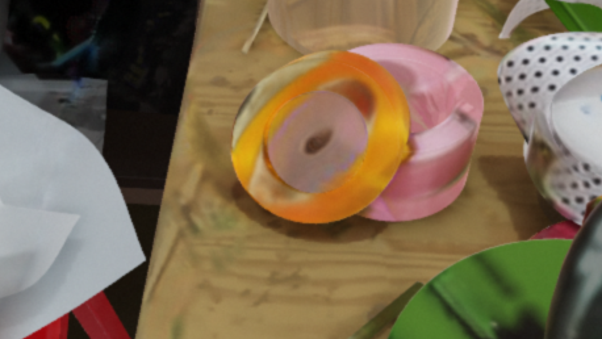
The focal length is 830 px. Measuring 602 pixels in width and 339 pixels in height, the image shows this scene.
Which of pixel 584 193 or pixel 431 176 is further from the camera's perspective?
pixel 431 176

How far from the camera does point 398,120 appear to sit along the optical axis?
30.9cm

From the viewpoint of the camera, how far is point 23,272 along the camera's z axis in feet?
1.927

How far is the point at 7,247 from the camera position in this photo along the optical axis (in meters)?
0.593

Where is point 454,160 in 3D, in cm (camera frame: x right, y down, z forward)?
(6.1, -0.3, 32.9)

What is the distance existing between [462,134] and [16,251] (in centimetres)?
38.6

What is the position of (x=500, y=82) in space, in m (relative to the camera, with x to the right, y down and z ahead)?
(0.078, -0.034, 0.325)

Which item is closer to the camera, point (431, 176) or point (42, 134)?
point (431, 176)

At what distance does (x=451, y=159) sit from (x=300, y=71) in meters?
0.069

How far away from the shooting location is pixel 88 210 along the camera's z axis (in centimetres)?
64.5

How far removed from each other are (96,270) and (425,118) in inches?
13.71

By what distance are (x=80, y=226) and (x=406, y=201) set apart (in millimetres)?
375

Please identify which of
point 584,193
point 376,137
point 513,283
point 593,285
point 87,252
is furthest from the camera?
point 87,252

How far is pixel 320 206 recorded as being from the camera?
1.056 ft

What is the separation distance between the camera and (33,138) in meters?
0.672

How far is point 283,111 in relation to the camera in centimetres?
31.7

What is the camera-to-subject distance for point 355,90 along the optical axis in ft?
1.017
